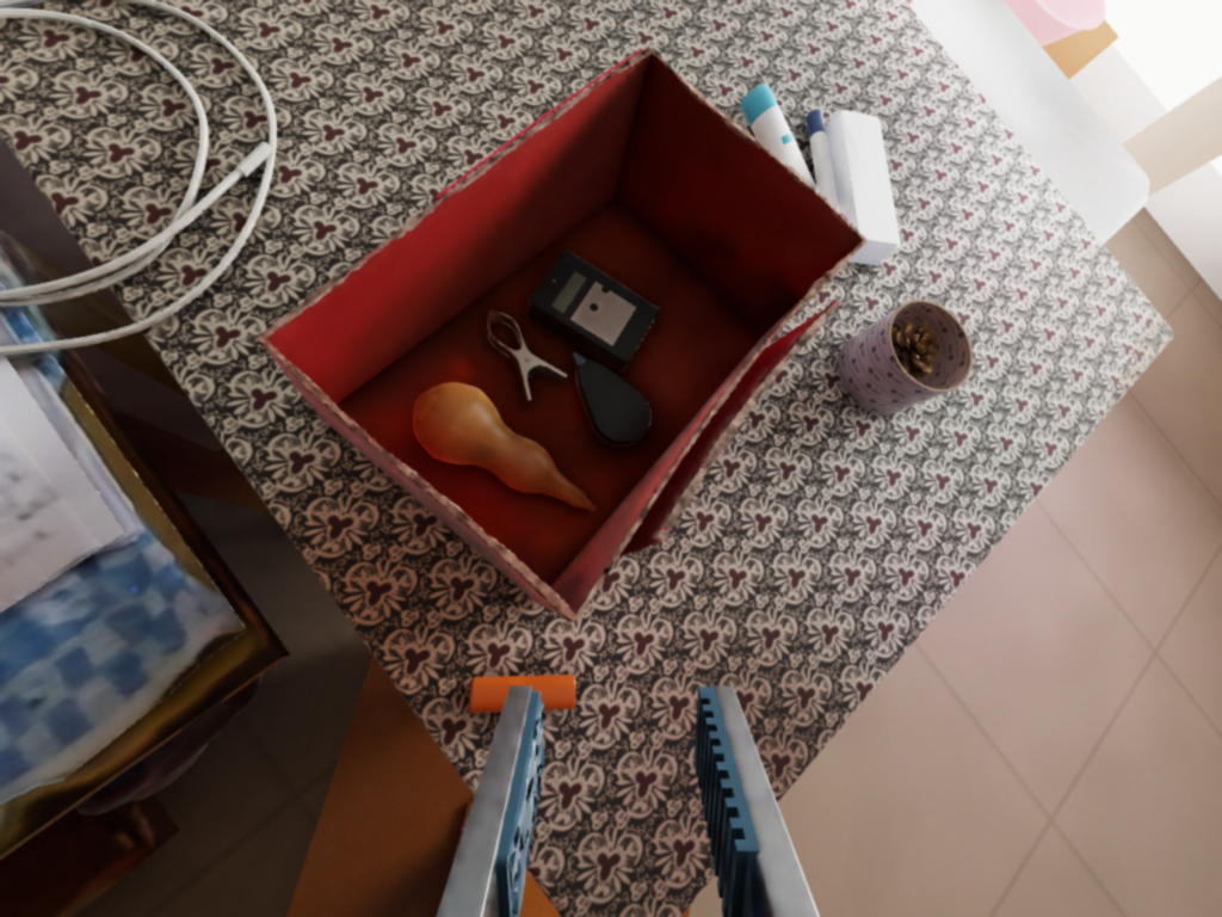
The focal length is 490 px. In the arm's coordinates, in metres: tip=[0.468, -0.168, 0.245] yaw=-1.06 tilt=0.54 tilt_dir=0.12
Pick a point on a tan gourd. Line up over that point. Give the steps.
Tan gourd: at (463, 434)
Spot straight below the gripper: (543, 628)
Error right in the picture ≈ -0.058 m
Error up in the picture ≈ 0.118 m
Picture right, in the arm's axes = (cos(yaw), sin(yaw)) = (cos(-1.06), sin(-1.06)) = (0.489, -0.872)
Picture up, in the arm's axes = (-sin(yaw), cos(yaw)) = (0.872, 0.489)
Move = error right × picture right + error up × picture up = -0.058 × (0.489, -0.872) + 0.118 × (0.872, 0.489) = (0.075, 0.108) m
Goal = tip + move = (0.468, -0.168) + (0.075, 0.108) = (0.543, -0.060) m
Distance to move = √(0.075² + 0.108²) = 0.131 m
Lined up already (within 0.02 m)? 0.131 ≥ 0.02, so no
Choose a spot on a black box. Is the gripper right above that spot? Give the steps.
Black box: at (605, 309)
Spot straight below the gripper: (543, 628)
Error right in the picture ≈ 0.035 m
Error up in the picture ≈ 0.226 m
Picture right, in the arm's axes = (cos(yaw), sin(yaw)) = (cos(-1.06), sin(-1.06)) = (0.489, -0.872)
Picture up, in the arm's axes = (-sin(yaw), cos(yaw)) = (0.872, 0.489)
Move = error right × picture right + error up × picture up = 0.035 × (0.489, -0.872) + 0.226 × (0.872, 0.489) = (0.214, 0.080) m
Goal = tip + move = (0.468, -0.168) + (0.214, 0.080) = (0.682, -0.088) m
Distance to move = √(0.214² + 0.080²) = 0.228 m
Lined up (within 0.02 m)? 0.228 ≥ 0.02, so no
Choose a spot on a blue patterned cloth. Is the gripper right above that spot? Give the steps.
Blue patterned cloth: at (128, 633)
Spot straight below the gripper: (543, 628)
Error right in the picture ≈ -0.239 m
Error up in the picture ≈ 0.002 m
Picture right, in the arm's axes = (cos(yaw), sin(yaw)) = (cos(-1.06), sin(-1.06)) = (0.489, -0.872)
Picture up, in the arm's axes = (-sin(yaw), cos(yaw)) = (0.872, 0.489)
Move = error right × picture right + error up × picture up = -0.239 × (0.489, -0.872) + 0.002 × (0.872, 0.489) = (-0.115, 0.209) m
Goal = tip + move = (0.468, -0.168) + (-0.115, 0.209) = (0.353, 0.041) m
Distance to move = √((-0.115)² + 0.209²) = 0.239 m
Lined up (within 0.02 m)? 0.239 ≥ 0.02, so no
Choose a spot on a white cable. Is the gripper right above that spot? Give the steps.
White cable: at (152, 246)
Spot straight below the gripper: (543, 628)
Error right in the picture ≈ -0.258 m
Error up in the picture ≈ 0.237 m
Picture right, in the arm's axes = (cos(yaw), sin(yaw)) = (cos(-1.06), sin(-1.06)) = (0.489, -0.872)
Picture up, in the arm's axes = (-sin(yaw), cos(yaw)) = (0.872, 0.489)
Move = error right × picture right + error up × picture up = -0.258 × (0.489, -0.872) + 0.237 × (0.872, 0.489) = (0.081, 0.341) m
Goal = tip + move = (0.468, -0.168) + (0.081, 0.341) = (0.549, 0.173) m
Distance to move = √(0.081² + 0.341²) = 0.350 m
Lined up (within 0.02 m)? 0.350 ≥ 0.02, so no
